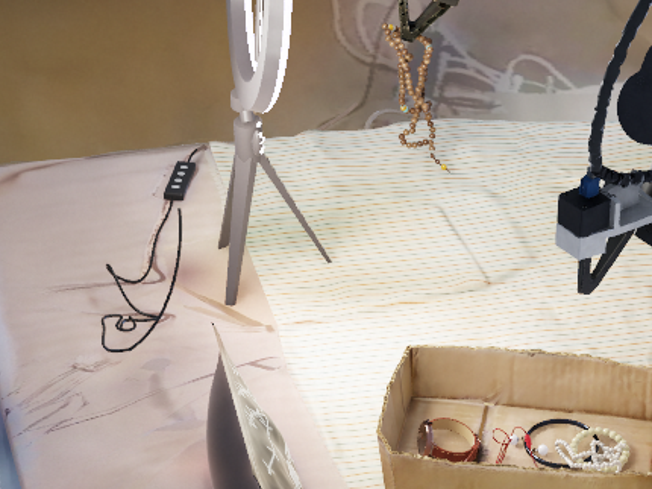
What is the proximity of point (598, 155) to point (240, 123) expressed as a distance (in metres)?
0.674

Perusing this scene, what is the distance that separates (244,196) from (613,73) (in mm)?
733

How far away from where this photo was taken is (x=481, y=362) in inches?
89.32

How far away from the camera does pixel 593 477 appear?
6.922 feet

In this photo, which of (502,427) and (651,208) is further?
(502,427)

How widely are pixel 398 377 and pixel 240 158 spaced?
0.300 metres

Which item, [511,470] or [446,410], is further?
[446,410]

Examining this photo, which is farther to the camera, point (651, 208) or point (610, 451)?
point (610, 451)

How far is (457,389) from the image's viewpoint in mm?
2286

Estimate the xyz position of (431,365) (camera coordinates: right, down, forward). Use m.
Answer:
(0.099, 0.114, 2.277)

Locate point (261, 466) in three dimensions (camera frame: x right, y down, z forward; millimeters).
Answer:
(-55, 189, 2058)

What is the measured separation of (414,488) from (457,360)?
0.162 m

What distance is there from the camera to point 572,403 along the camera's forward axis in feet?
7.447

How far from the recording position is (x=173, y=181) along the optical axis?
2611 millimetres

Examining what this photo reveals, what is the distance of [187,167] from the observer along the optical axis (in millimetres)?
2633

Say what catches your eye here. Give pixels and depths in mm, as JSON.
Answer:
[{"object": "wristwatch", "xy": [454, 424], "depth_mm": 2245}, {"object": "brown bead necklace", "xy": [417, 99], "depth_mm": 2574}, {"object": "ring light", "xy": [267, 44], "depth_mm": 2208}, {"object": "brown cardboard box", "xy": [461, 381], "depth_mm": 2282}]

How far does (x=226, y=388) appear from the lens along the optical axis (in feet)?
7.096

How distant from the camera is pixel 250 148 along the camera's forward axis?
2382mm
